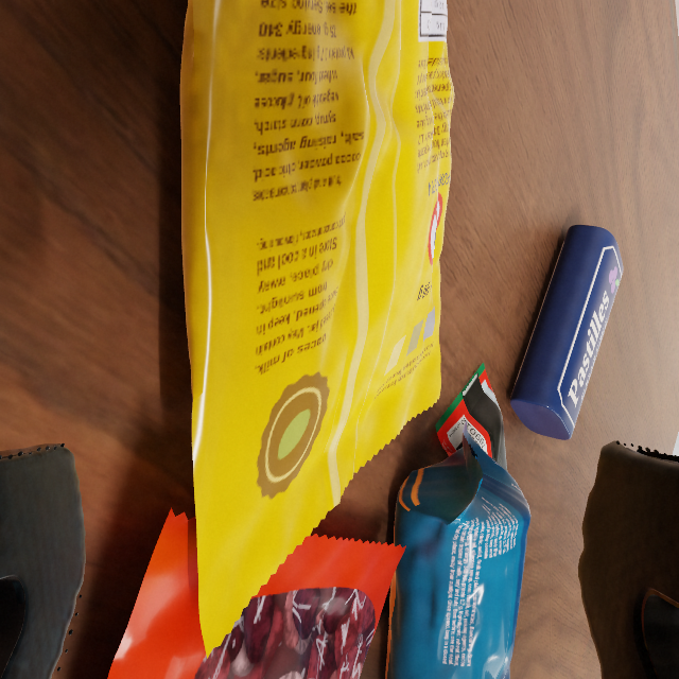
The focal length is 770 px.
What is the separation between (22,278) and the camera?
0.381 ft

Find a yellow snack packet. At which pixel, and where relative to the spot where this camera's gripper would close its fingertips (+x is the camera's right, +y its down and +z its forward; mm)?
(343, 320), offset (1, -20, 71)

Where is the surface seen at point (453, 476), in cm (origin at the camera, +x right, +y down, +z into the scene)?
(3.4, 4.1, 23.2)

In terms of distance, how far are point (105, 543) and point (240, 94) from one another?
3.26 inches

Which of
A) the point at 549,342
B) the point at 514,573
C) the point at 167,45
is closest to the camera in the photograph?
the point at 167,45

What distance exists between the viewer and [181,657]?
131 mm

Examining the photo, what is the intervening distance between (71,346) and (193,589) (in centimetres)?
4.6

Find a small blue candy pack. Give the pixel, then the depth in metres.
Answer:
(540, 400), 0.288 metres

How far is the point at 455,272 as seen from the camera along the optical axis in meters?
0.242

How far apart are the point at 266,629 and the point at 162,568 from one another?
46 mm

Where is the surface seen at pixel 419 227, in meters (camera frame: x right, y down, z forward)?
(0.017, -0.023, 0.162)

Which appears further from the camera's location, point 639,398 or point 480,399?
point 639,398

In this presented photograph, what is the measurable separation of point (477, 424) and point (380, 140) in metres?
0.147

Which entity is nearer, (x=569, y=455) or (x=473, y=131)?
(x=473, y=131)

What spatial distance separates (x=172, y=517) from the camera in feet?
0.398

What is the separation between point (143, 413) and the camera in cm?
14.2

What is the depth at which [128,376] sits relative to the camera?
13.7 cm

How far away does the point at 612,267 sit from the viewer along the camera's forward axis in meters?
0.315

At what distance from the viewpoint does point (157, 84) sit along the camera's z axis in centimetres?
13.1
